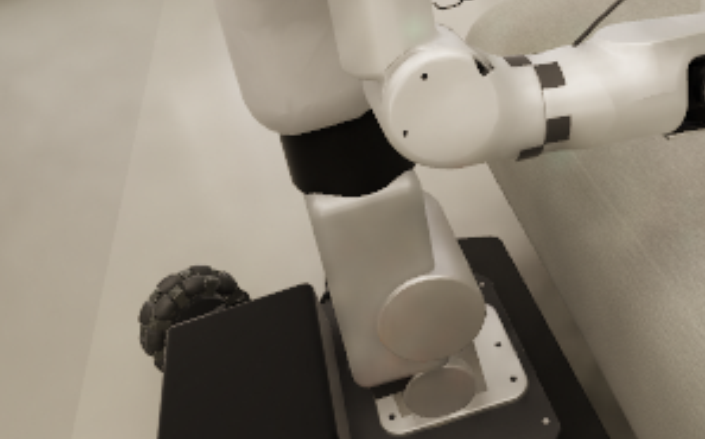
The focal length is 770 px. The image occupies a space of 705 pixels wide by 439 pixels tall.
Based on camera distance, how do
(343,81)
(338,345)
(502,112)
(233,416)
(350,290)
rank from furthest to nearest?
(338,345), (233,416), (350,290), (343,81), (502,112)

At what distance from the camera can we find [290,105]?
596mm

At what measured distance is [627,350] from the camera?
27.67 inches

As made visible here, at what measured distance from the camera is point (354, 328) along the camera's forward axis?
758 mm

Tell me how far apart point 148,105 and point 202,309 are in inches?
48.55

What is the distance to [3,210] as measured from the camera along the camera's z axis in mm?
1975

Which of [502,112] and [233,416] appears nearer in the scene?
[502,112]

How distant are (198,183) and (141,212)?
14.4 centimetres

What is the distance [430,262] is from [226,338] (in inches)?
12.55

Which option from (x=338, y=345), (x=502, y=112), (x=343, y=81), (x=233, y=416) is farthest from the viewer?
(x=338, y=345)

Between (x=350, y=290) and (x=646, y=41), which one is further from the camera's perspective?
(x=350, y=290)

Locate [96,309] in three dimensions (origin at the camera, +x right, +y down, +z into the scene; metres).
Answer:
(-0.500, 0.174, 1.489)

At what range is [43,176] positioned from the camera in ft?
6.783

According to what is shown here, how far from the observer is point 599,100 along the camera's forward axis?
488 millimetres

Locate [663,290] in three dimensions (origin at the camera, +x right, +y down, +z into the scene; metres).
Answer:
(0.251, 0.057, 0.644)

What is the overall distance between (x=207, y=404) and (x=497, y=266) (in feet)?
1.613

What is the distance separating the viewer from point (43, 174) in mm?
2080

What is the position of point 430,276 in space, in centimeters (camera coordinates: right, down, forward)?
(7.3, 5.3, 73.6)

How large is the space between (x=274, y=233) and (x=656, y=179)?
912 millimetres

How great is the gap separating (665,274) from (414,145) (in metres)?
0.291

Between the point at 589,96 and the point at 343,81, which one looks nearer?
the point at 589,96

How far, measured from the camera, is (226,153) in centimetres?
185.6

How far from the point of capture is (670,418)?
633 mm
